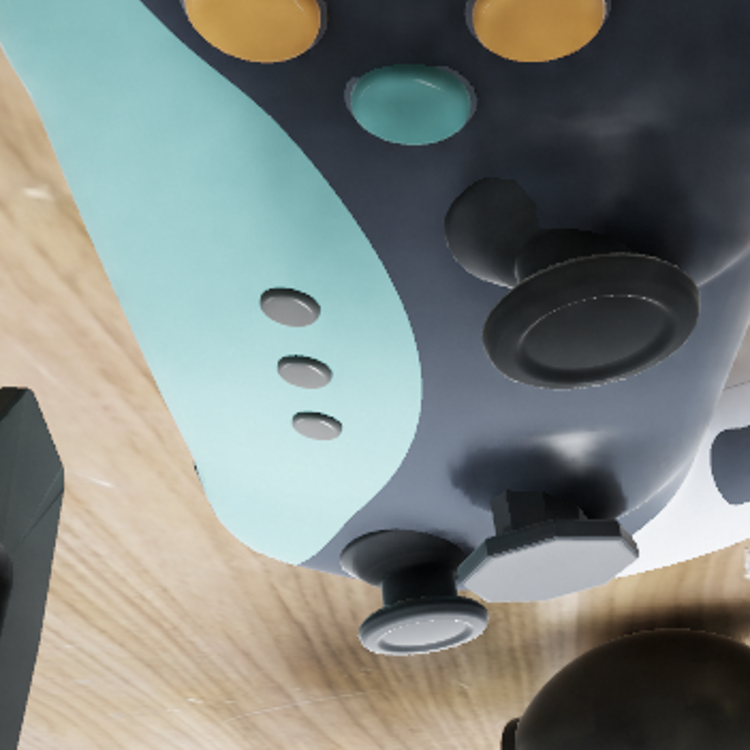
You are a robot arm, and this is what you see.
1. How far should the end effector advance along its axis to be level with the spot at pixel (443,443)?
0.007m
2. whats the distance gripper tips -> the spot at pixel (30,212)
0.090m
